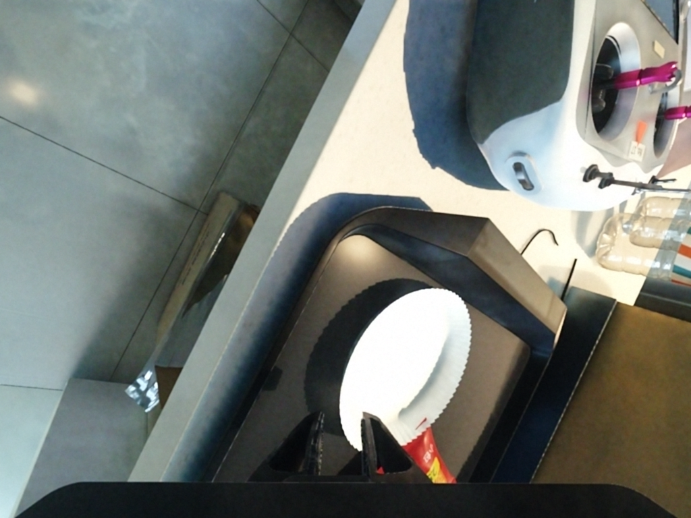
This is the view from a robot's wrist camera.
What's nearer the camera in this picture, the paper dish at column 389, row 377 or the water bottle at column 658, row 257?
paper dish

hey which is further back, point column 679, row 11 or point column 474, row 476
point column 474, row 476

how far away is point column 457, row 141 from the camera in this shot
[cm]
17.4

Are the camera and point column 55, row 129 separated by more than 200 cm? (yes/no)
no

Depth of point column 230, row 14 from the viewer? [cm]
79.4

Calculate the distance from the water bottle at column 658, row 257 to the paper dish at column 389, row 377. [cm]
31.0

